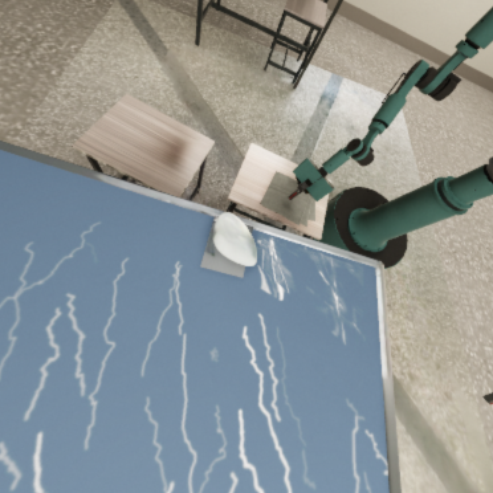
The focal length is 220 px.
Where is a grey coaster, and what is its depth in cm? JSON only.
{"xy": [214, 260], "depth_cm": 40.9}
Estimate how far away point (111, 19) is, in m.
1.617
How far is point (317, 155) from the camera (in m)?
1.664
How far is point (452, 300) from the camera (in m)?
1.497
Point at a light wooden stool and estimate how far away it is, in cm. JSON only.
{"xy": [257, 183], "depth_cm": 88.5}
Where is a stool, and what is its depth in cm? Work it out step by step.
Pixel: (317, 15)
Endpoints: (277, 29), (315, 42)
Span in pixels = √((315 - 277)² + (42 - 29)²) = 40 px
Real span ≈ 30.1 cm
Distance from the camera = focal length × real span / span in pixels = 220 × 30.1 / 40 = 165.6 cm
